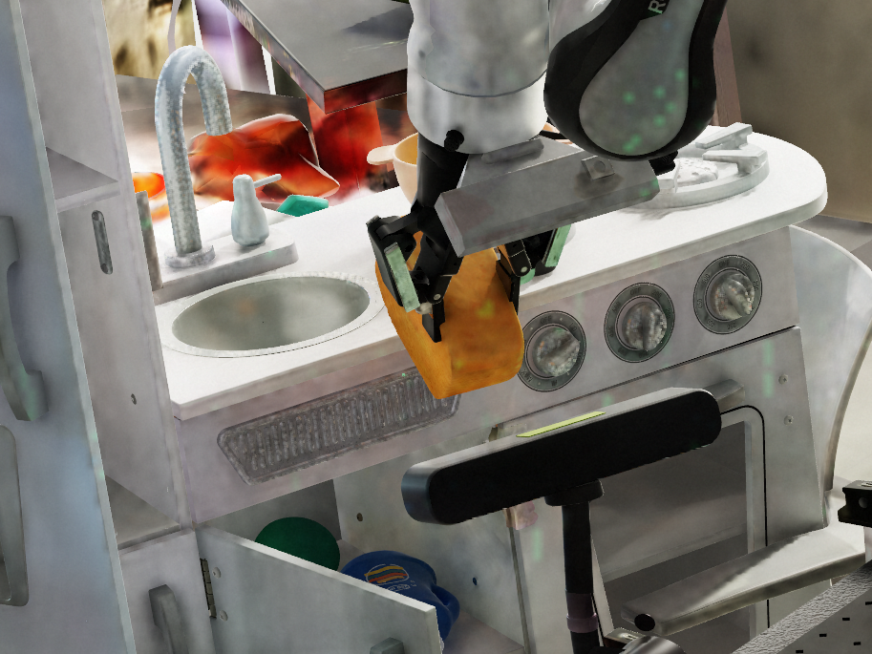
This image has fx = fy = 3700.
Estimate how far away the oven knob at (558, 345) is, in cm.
262.1
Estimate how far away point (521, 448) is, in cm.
188.4
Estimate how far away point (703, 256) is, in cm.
265.0
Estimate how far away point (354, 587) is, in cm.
238.1
